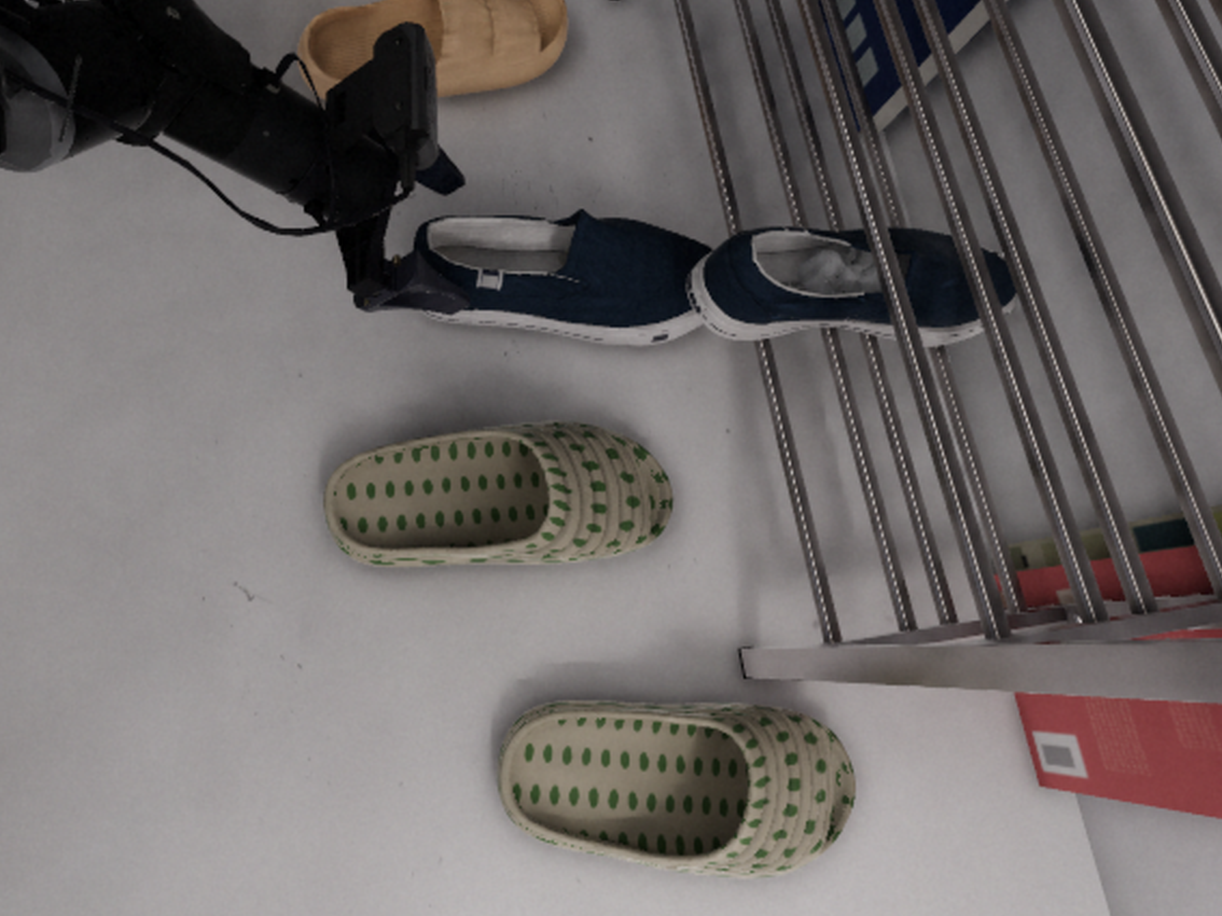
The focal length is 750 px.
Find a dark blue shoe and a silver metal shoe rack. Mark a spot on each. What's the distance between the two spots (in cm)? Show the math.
Dark blue shoe: at (744, 266), depth: about 48.9 cm
Silver metal shoe rack: at (1039, 654), depth: about 31.0 cm
Difference in the image plane: about 20.9 cm
Depth difference = 48.9 - 31.0 = 17.9 cm
Straight-line distance = sqrt(difference in the image plane^2 + depth difference^2) = sqrt(20.9^2 + 17.9^2) = 27.5 cm
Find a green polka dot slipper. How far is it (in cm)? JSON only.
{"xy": [600, 779], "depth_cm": 49.1}
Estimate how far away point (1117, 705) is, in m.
0.511
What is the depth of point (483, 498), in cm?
53.5
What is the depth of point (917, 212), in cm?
72.9
